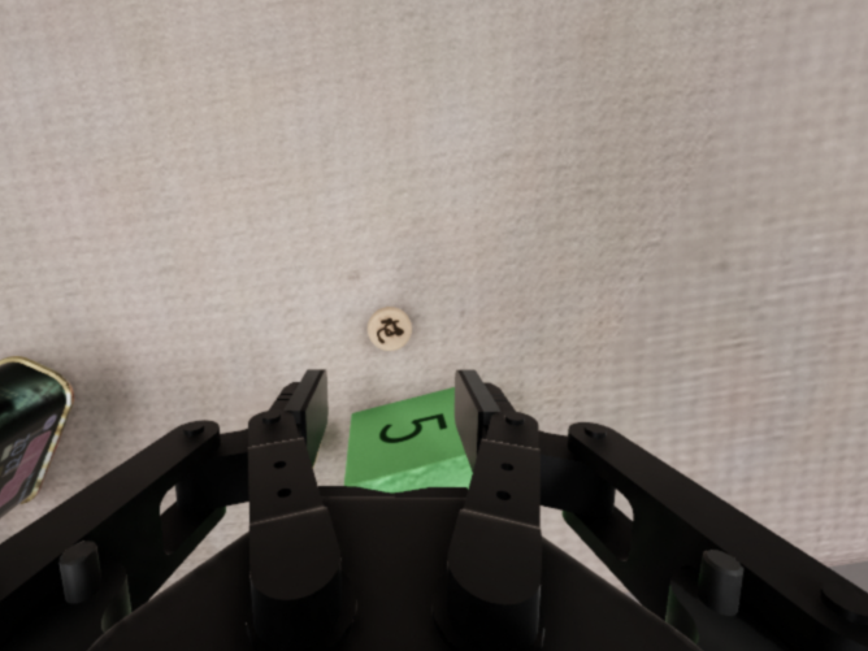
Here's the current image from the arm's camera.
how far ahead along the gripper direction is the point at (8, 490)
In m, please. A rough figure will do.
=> 0.05 m.
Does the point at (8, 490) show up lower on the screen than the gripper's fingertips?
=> Yes.
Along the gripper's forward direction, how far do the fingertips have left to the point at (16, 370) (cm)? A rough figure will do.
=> 7 cm.
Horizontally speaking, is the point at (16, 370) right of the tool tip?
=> No.
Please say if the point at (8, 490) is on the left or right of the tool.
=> Left.
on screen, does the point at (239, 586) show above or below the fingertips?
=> Below.
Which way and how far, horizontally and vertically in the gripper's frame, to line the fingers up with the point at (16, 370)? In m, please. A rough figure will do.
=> 0.21 m to the left, 0.02 m down.
